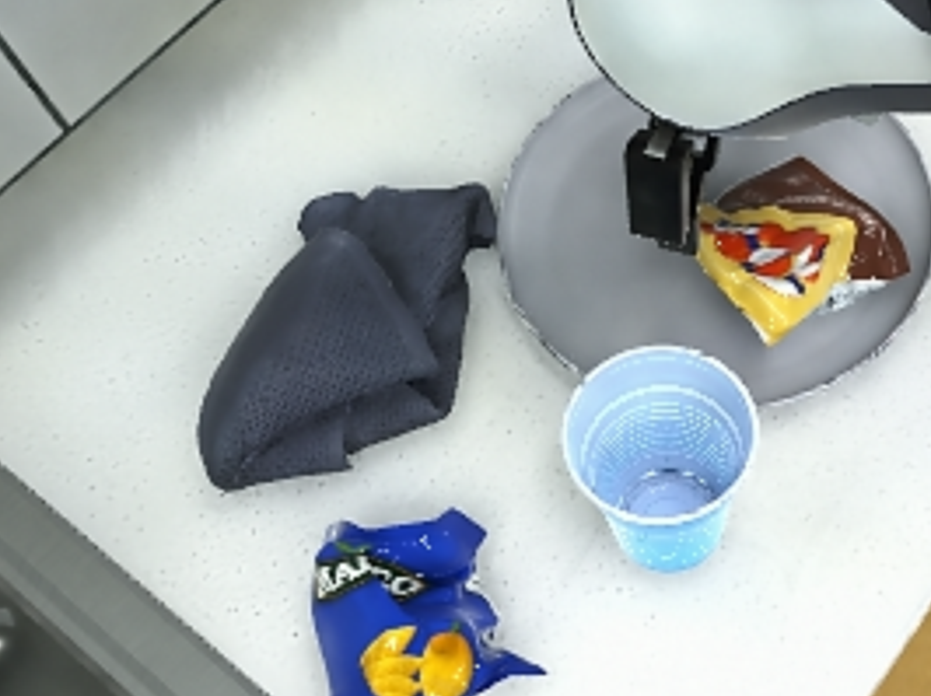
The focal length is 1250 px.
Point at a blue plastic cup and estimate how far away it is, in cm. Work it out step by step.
Pixel: (666, 512)
Edge pixels: (616, 535), (697, 349)
Size in pixels = √((697 − 616)² + (535 − 349)²) = 203 px
True size ≈ 10.2 cm
Distance = focal length × true size ÷ size in pixels = 1250 × 10.2 ÷ 203 = 62.8 cm
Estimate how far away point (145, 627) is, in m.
0.672
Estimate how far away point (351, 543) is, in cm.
62.2
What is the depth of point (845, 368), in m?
0.708
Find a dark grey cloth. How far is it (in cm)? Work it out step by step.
Pixel: (292, 375)
Edge pixels: (252, 312), (461, 363)
Size in pixels = √((461 − 252)² + (363 − 312)²) = 215 px
True size ≈ 12.0 cm
Distance = focal length × true size ÷ size in pixels = 1250 × 12.0 ÷ 215 = 69.8 cm
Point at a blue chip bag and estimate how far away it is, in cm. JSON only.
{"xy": [397, 620], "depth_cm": 59.5}
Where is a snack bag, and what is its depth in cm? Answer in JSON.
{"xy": [761, 239], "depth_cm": 71.5}
